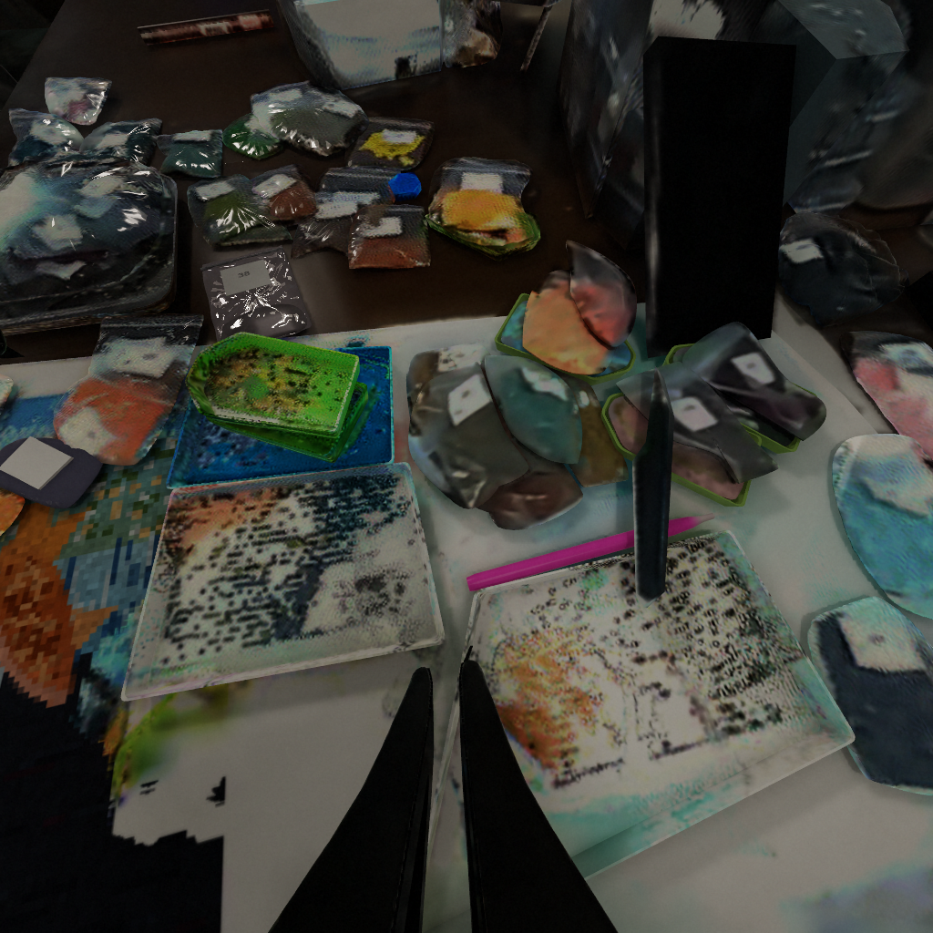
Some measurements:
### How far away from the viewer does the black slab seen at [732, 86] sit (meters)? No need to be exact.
0.19 meters

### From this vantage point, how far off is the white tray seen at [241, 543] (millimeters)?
161 millimeters

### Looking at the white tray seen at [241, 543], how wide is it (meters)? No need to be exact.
0.12 meters

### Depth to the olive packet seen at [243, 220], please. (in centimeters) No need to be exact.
25 centimeters

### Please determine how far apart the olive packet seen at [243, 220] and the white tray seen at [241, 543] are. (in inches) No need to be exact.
9 inches

